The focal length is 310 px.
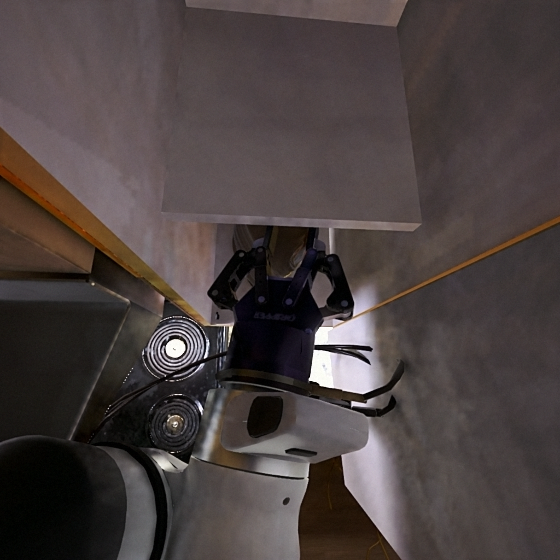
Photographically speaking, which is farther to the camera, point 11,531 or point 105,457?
point 105,457

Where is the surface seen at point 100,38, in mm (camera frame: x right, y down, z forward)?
(-86, -116, 147)

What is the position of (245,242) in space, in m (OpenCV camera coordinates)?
(-0.049, -0.054, 0.438)

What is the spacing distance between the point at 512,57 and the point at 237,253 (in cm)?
24.3

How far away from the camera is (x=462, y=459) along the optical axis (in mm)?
208

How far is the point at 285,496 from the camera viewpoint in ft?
0.633

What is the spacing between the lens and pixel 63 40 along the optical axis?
12.0 cm

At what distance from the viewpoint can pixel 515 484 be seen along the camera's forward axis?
6.54 inches

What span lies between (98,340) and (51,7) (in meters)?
0.208

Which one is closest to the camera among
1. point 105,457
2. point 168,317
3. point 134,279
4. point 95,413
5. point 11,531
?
point 11,531

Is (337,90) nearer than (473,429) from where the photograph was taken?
No

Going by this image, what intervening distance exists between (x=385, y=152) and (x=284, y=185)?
10.1cm

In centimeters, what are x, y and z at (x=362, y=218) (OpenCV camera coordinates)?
(7.0, -5.2, 26.0)

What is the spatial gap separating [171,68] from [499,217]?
278mm

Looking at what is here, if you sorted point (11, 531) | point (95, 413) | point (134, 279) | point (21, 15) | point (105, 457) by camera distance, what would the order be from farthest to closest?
point (95, 413) → point (134, 279) → point (105, 457) → point (11, 531) → point (21, 15)

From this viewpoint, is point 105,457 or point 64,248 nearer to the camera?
point 64,248

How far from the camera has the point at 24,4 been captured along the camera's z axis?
10.0cm

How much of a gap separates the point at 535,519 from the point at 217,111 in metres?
0.352

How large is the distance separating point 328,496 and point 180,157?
2.035m

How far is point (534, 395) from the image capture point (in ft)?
0.498

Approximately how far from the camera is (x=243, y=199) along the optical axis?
0.255m

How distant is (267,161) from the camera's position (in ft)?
0.876

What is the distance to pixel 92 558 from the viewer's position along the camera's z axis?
0.134m
